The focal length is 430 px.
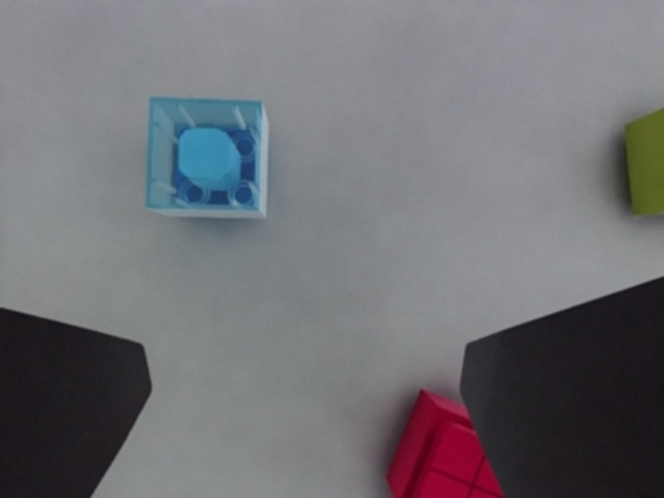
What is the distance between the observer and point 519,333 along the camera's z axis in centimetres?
6.0

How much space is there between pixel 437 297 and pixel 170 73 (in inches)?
4.69

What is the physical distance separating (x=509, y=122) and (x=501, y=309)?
6.6 centimetres

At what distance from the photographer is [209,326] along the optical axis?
144 mm

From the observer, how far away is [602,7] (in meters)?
0.157

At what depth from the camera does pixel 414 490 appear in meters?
0.126

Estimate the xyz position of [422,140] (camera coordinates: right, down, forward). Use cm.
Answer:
(3.1, -3.8, 15.1)

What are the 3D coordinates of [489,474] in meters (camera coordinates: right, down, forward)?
(0.045, 0.064, 0.123)

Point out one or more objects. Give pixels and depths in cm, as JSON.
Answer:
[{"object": "clear blue toy brick", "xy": [193, 139], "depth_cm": 12.3}]

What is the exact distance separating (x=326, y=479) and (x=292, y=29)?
0.504 ft

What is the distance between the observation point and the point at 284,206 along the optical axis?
5.80 inches

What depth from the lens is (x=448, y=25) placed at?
15.3cm

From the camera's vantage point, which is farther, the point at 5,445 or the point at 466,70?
the point at 466,70

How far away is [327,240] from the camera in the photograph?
14.8cm

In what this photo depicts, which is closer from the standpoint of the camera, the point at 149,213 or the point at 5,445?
the point at 5,445

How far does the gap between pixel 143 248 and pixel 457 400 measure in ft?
0.386

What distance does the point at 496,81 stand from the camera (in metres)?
0.153
